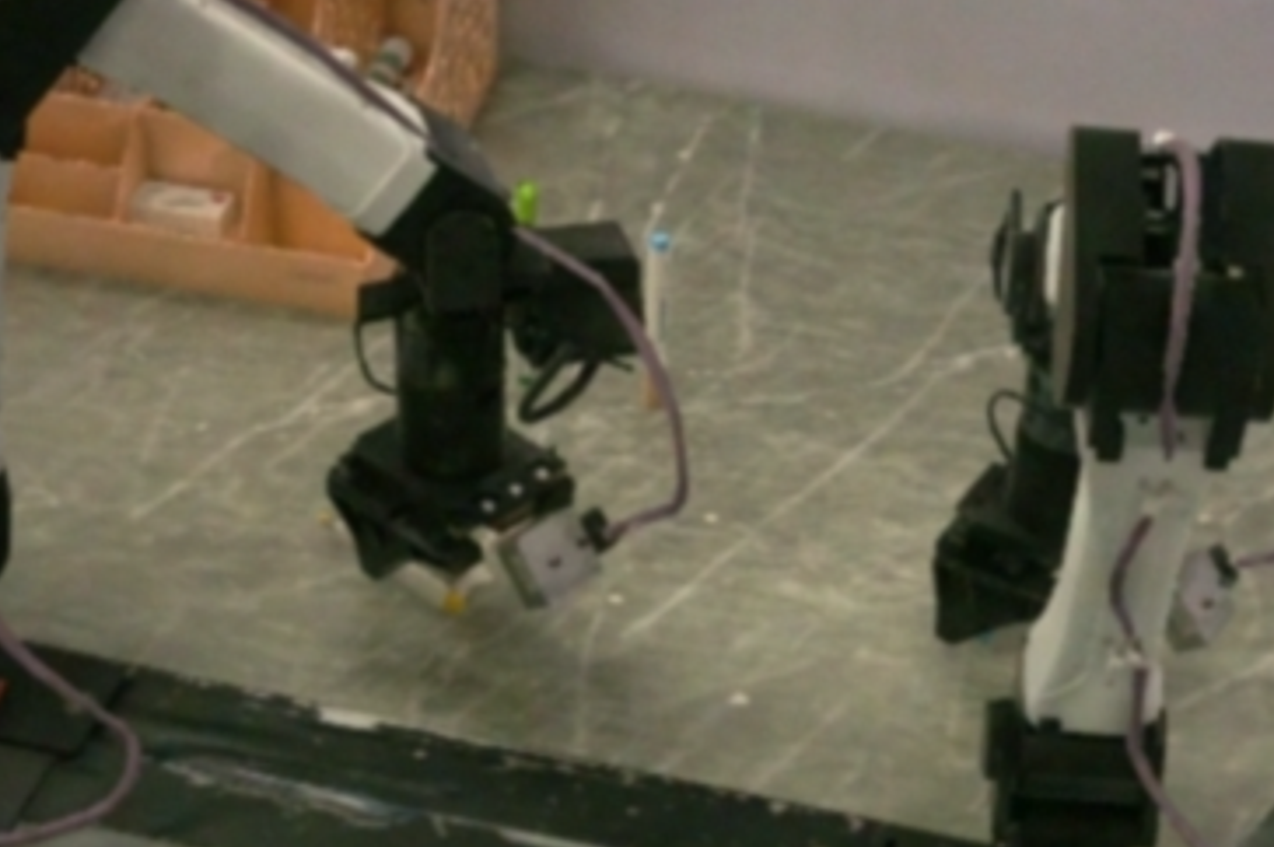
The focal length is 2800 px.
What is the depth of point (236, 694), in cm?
149.7
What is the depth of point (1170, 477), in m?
1.204
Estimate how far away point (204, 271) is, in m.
1.766
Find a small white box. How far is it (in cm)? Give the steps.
Position in the image: (183, 204)
Edge pixels: (133, 200), (232, 216)
Size in the image = √((232 - 133)² + (216 - 200)²) = 100 px
Real size ≈ 6.2 cm
Depth = focal length × real size / size in the image = 2800 × 6.2 / 100 = 173.6 cm
